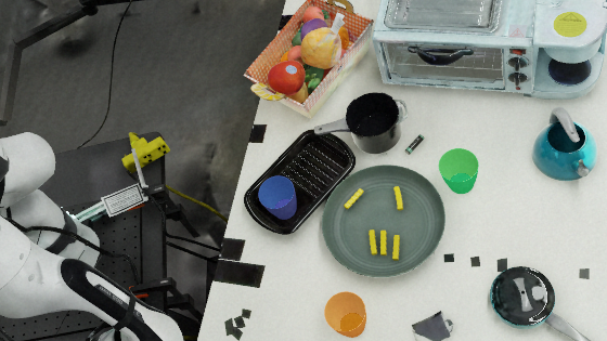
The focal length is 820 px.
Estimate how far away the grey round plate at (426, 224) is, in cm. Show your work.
Physical size: about 25.0 cm
Edge pixels: (322, 221), (445, 221)
Apparent size = 445 - 322 = 123 px
Distance from the camera = focal length * physical size / apparent size = 820 * 25.0 / 123 = 166.7 cm
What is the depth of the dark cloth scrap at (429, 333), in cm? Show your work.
Physical size: about 7.6 cm
Edge pixels: (416, 340), (453, 323)
Apparent size = sqrt((453 - 416)^2 + (340 - 323)^2) = 41 px
Distance from the camera = focal length * physical size / apparent size = 820 * 7.6 / 41 = 152.0 cm
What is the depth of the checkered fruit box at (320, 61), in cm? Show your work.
Physical size: about 18.7 cm
Edge pixels: (281, 29), (343, 81)
Apparent size = sqrt((343 - 281)^2 + (81 - 29)^2) = 81 px
Distance from the camera = focal length * physical size / apparent size = 820 * 18.7 / 81 = 189.3 cm
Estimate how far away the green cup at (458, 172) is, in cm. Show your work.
Physical size: about 9.2 cm
Edge pixels: (458, 148), (458, 193)
Apparent size = 193 - 148 = 45 px
Distance from the camera = focal length * physical size / apparent size = 820 * 9.2 / 45 = 167.6 cm
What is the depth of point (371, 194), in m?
1.717
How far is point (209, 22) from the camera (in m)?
3.173
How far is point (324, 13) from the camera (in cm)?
191.7
